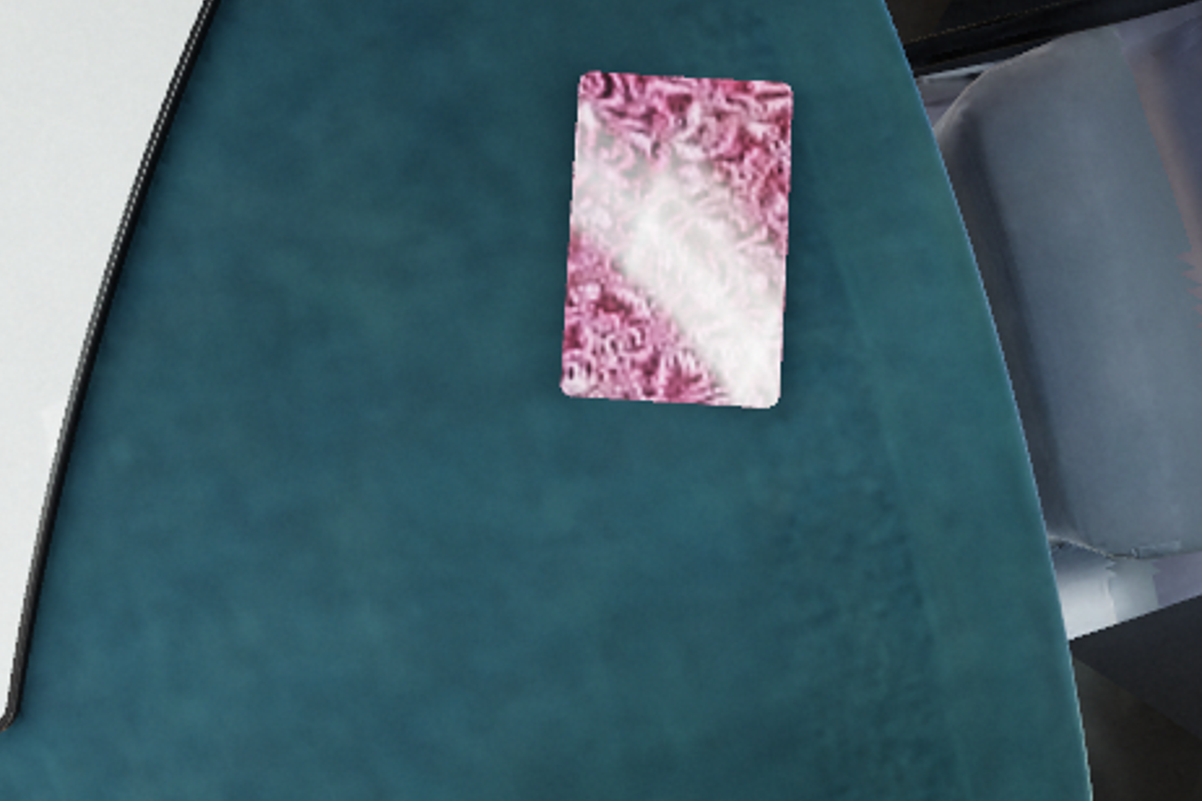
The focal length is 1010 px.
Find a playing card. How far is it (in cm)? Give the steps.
Position in the image: (701, 146)
Edge pixels: (570, 233), (785, 245)
Span in the image = sqrt((785 - 570)^2 + (245 - 233)^2) = 215 px
Physical span ≈ 5.5 cm
Distance from the camera = focal length * physical span / span in the image = 1010 * 5.5 / 215 = 25.8 cm
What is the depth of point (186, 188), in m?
0.26
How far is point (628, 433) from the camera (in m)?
0.26
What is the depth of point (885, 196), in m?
0.25
